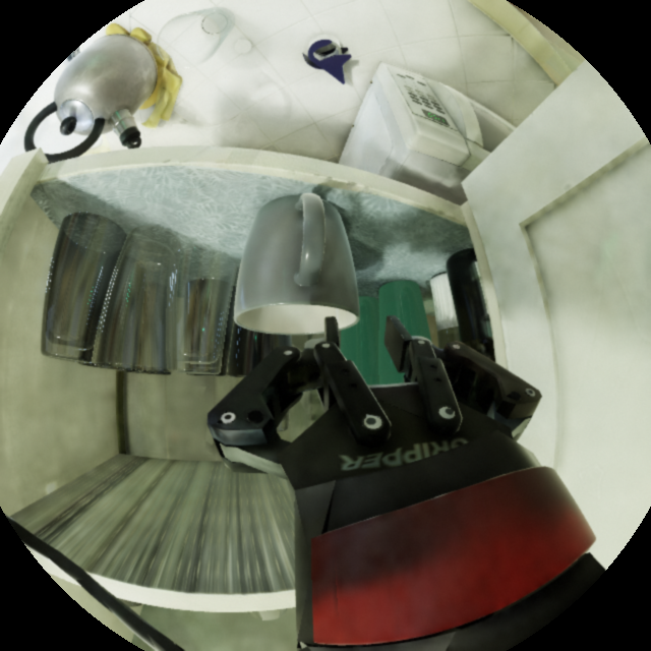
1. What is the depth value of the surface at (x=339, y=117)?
40.8cm
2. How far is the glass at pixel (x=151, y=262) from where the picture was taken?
18.7cm
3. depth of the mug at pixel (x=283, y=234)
16.7cm
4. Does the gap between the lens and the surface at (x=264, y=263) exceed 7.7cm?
Yes
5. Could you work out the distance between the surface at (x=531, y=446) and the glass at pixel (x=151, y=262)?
33.1cm
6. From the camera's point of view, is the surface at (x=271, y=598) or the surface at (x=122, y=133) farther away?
The surface at (x=122, y=133)
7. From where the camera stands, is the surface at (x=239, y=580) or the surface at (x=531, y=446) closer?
The surface at (x=239, y=580)
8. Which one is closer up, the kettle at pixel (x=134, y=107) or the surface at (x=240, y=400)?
The surface at (x=240, y=400)
